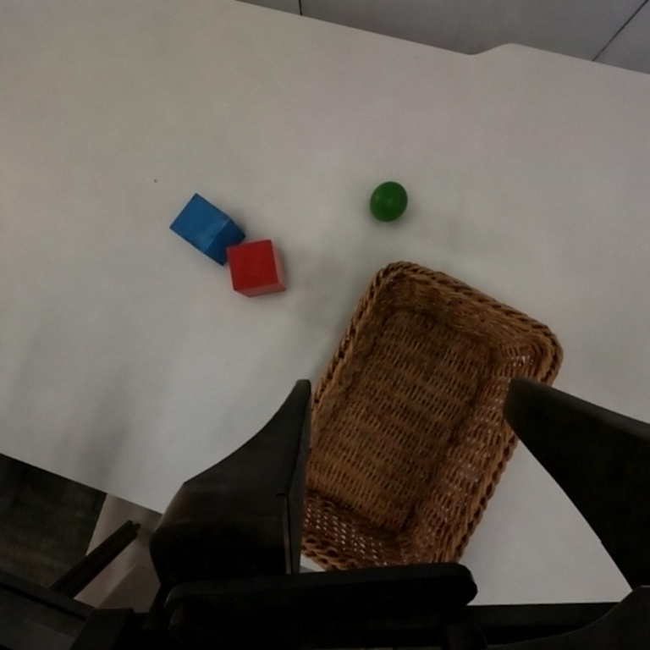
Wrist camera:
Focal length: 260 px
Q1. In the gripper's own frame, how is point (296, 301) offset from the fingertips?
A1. 7.0 cm to the left / 1.5 cm down / 21.4 cm forward

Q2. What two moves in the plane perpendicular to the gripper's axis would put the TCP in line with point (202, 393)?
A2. 18.7 cm to the left / 12.0 cm down

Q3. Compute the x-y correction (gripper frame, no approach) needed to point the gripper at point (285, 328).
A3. 8.4 cm to the left / 4.5 cm down

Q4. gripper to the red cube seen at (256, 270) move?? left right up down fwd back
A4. 10.8 cm to the left / 2.9 cm up / 18.2 cm forward

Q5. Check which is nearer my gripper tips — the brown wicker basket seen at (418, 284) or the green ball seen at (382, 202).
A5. the brown wicker basket

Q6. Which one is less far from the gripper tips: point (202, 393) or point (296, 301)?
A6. point (296, 301)

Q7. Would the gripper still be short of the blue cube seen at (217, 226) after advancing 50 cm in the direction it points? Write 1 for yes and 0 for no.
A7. 0

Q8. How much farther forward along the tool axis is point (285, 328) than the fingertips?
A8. 20.1 cm

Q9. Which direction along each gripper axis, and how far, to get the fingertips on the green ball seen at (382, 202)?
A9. 2.9 cm to the right / 9.8 cm up / 21.6 cm forward

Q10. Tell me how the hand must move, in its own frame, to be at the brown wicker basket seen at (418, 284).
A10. 5.9 cm to the right / 1.8 cm up / 15.9 cm forward

